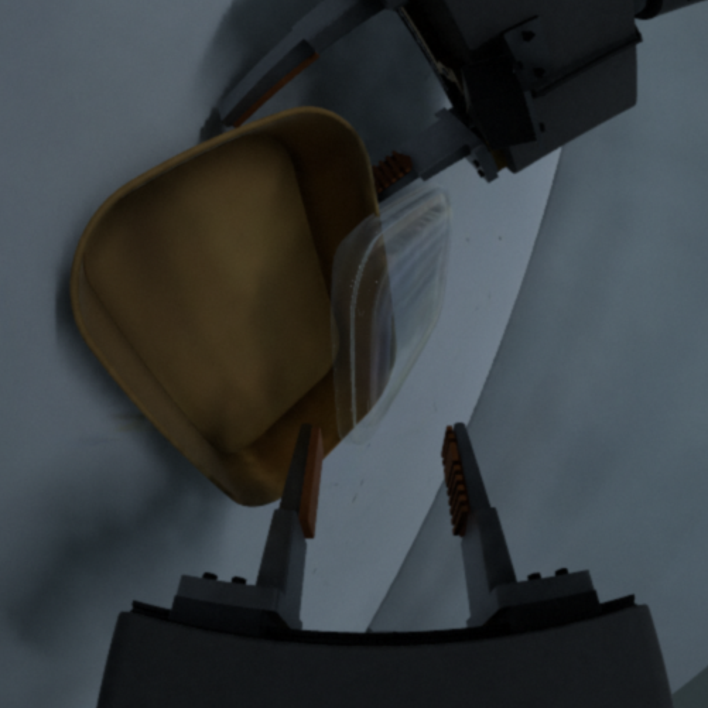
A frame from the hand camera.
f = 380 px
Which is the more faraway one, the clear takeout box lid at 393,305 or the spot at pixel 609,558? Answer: the spot at pixel 609,558
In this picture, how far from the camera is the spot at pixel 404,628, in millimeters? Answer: 641 mm
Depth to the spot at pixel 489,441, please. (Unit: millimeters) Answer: 520 mm
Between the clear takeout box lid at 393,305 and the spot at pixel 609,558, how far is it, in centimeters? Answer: 51.8 cm
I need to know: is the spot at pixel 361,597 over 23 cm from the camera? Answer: yes
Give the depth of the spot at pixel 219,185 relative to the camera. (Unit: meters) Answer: 0.132 m
